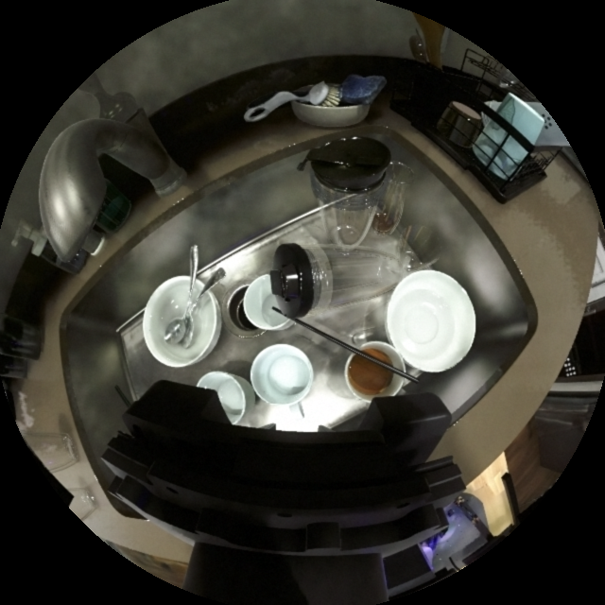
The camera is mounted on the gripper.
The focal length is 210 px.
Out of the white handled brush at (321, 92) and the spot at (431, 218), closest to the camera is the white handled brush at (321, 92).
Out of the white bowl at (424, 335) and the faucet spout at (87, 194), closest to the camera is the faucet spout.
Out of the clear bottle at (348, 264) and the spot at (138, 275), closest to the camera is the clear bottle at (348, 264).
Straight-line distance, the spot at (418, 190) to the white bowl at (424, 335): 25.2cm.
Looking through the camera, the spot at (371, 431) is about 3.6cm away.
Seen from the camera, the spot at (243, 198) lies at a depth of 32.0cm.
